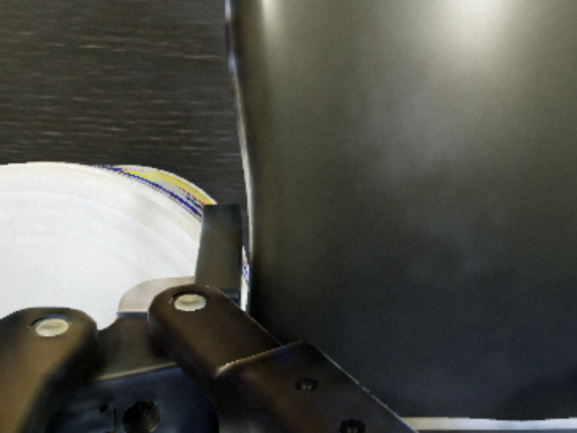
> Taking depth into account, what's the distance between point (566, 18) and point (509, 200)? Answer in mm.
30 millimeters
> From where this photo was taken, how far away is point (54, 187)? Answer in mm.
181 millimeters
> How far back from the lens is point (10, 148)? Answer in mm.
382 millimeters
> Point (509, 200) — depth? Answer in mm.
131 millimeters
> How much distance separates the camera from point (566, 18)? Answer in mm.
131 millimeters
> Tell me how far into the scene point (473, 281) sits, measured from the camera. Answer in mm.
131 millimeters
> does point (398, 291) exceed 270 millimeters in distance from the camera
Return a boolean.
false
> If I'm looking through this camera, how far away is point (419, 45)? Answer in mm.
128 millimeters
